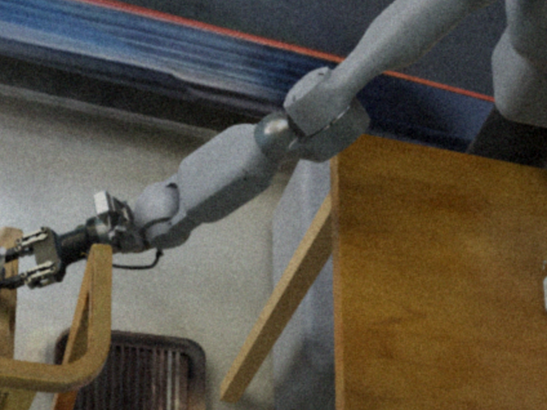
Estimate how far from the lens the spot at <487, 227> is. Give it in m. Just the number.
3.26
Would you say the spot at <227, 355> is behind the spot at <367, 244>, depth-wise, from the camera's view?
yes
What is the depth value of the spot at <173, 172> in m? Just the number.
4.11
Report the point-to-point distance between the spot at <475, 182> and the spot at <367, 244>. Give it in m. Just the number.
0.25
